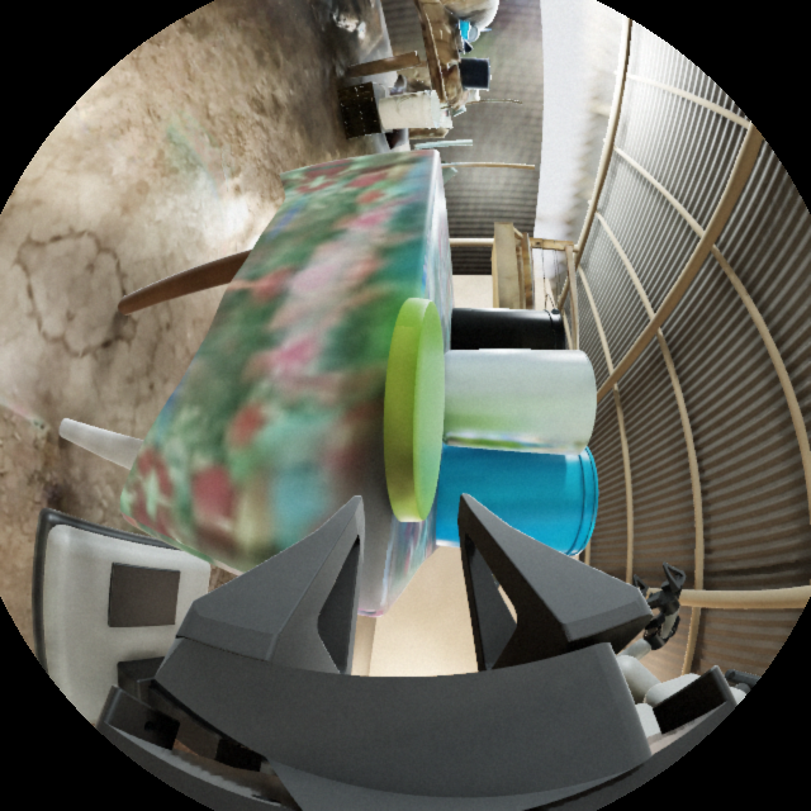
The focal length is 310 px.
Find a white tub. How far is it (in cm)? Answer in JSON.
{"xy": [534, 397], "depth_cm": 30.6}
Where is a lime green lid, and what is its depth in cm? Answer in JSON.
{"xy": [407, 404], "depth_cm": 12.5}
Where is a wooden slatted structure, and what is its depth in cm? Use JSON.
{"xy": [513, 254], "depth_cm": 67.9}
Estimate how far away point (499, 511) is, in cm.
36.0
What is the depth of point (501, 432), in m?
0.326
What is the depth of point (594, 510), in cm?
32.7
